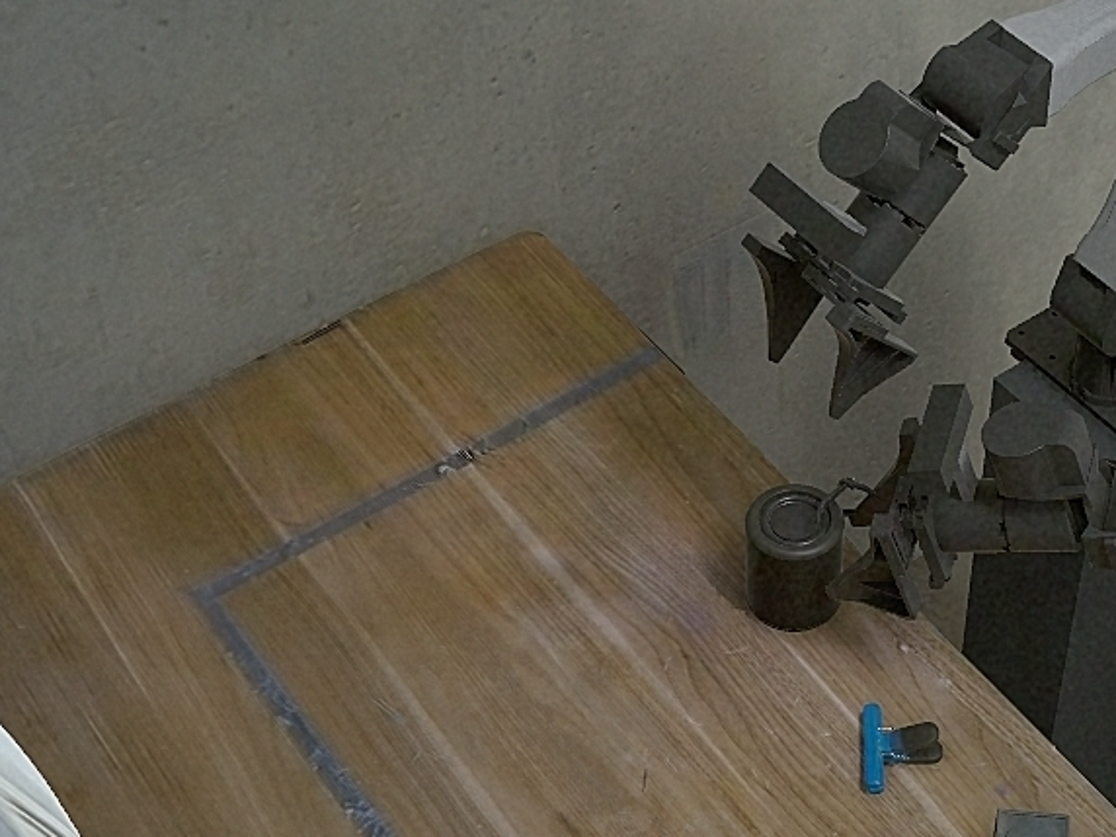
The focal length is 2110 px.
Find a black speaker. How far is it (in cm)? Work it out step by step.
Position in the image: (789, 574)
Endpoints: (768, 626), (819, 487)
Size in the image = sqrt((819 - 768)^2 + (626 - 487)^2) = 148 px
Physical size: about 12.5 cm
Depth = focal length * physical size / size in the image = 2110 * 12.5 / 148 = 178.2 cm
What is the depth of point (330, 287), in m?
2.003
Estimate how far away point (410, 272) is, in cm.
204.6
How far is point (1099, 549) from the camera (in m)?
1.546
